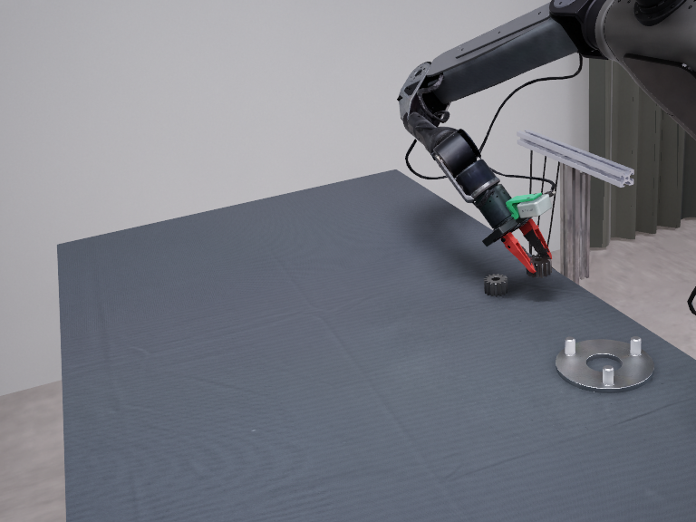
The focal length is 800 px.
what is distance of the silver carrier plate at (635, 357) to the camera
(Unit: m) It's about 1.18 m away.
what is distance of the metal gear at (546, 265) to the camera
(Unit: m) It's about 1.35 m away.
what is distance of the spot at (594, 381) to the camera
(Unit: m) It's about 1.14 m away.
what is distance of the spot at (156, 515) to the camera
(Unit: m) It's about 1.00 m away.
